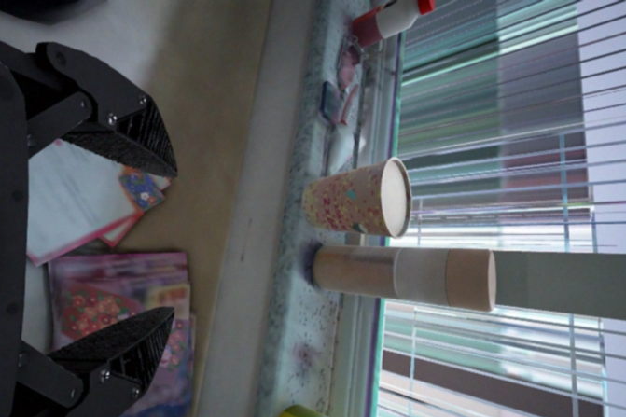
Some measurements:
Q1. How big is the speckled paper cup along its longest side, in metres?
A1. approx. 0.135 metres

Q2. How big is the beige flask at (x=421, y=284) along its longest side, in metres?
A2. approx. 0.161 metres

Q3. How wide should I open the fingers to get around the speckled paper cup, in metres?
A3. approx. 0.079 metres

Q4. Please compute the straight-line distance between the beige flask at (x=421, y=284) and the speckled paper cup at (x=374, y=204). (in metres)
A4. approx. 0.096 metres

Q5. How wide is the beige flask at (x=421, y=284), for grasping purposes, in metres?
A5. approx. 0.060 metres

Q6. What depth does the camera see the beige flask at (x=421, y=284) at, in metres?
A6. approx. 0.310 metres

